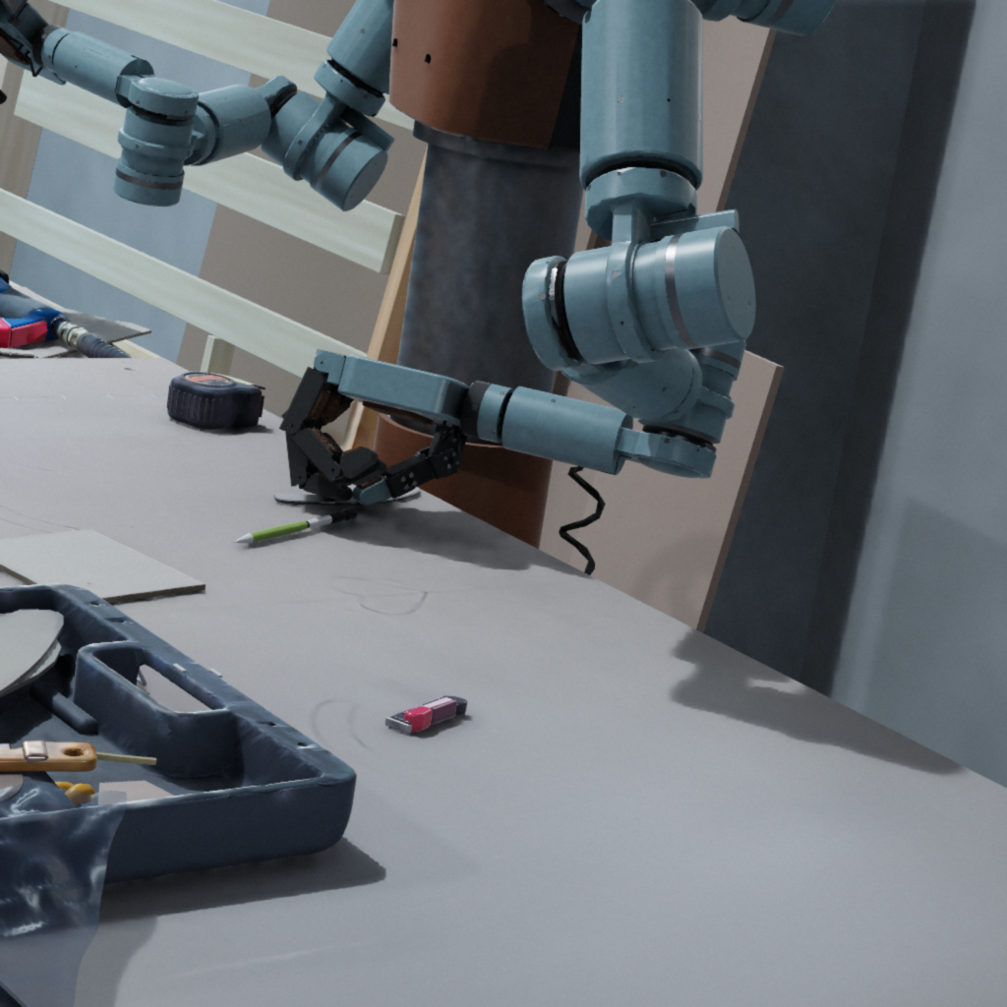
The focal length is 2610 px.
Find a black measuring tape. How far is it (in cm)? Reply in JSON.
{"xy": [207, 392], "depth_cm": 218.4}
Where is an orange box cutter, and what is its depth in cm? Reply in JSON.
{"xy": [63, 752], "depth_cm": 129.3}
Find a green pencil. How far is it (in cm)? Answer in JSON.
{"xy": [249, 538], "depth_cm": 188.4}
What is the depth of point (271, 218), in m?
3.811
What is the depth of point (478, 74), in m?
2.077
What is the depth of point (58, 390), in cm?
225.6
